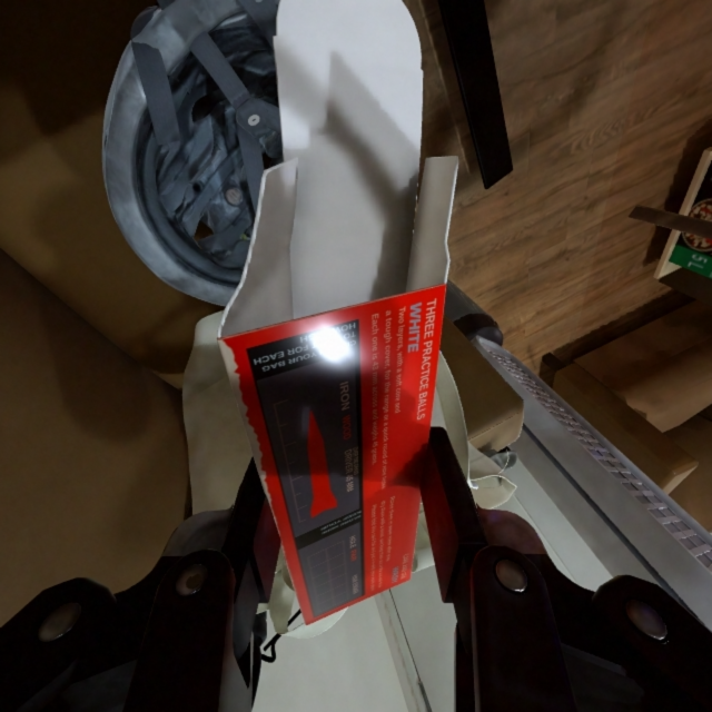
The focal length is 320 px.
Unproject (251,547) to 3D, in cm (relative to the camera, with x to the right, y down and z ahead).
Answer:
(-2.0, 3.7, 6.2)

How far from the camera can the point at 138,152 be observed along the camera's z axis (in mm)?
238

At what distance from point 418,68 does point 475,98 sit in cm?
87.5

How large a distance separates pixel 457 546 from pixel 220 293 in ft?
0.95

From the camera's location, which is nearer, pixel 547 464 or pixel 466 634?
pixel 466 634

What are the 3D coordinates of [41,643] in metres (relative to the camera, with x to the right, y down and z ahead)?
(-0.045, 0.042, 0.046)

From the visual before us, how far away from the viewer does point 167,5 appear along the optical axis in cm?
20.0

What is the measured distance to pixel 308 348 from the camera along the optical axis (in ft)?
0.19

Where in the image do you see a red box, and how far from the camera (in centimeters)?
(366, 287), 10.4 centimeters

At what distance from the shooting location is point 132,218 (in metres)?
0.24

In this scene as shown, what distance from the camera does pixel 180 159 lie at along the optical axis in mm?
280

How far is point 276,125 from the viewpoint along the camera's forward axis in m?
0.25

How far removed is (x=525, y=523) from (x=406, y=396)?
0.121 ft

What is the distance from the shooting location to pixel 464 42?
66.4cm

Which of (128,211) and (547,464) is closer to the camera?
(128,211)

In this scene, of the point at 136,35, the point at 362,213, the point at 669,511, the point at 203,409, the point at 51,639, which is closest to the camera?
the point at 51,639

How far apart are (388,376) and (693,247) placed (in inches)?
69.65

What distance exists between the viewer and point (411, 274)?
0.10m
